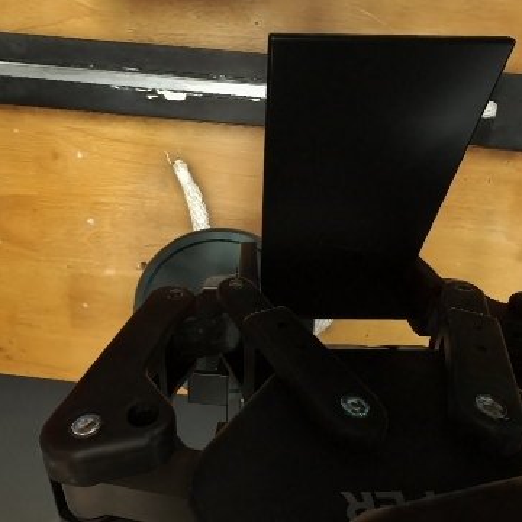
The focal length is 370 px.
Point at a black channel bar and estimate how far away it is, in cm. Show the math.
Position in the image: (65, 77)
Edge pixels: (70, 111), (76, 37)
Size in pixels = sqrt((76 - 70)**2 + (111 - 37)**2) = 74 px
Physical size ~ 7.0 cm
Distance from the camera = focal length * physical size / size in pixels = 370 * 7.0 / 74 = 35.0 cm
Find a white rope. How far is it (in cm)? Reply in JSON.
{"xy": [183, 173], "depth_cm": 38.0}
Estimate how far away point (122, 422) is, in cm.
6.9
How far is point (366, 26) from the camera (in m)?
0.366
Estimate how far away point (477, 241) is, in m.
0.397
